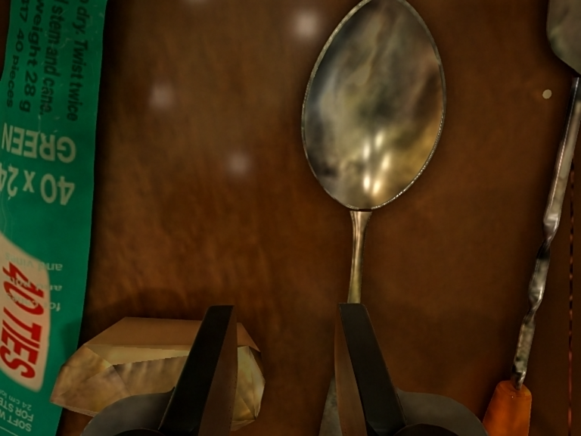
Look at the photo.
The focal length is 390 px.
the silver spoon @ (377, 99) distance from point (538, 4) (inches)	2.3
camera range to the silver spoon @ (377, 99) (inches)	5.0
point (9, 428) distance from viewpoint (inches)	6.3
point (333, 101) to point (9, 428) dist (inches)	7.2
